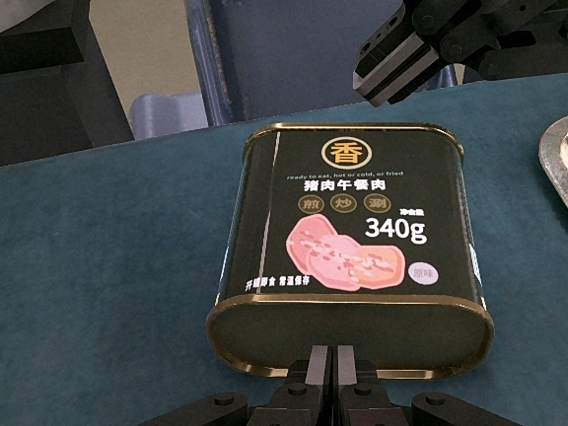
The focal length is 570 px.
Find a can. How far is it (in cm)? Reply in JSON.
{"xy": [306, 215], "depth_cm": 20.8}
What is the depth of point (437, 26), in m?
0.229
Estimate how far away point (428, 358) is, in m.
0.213
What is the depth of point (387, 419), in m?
0.122
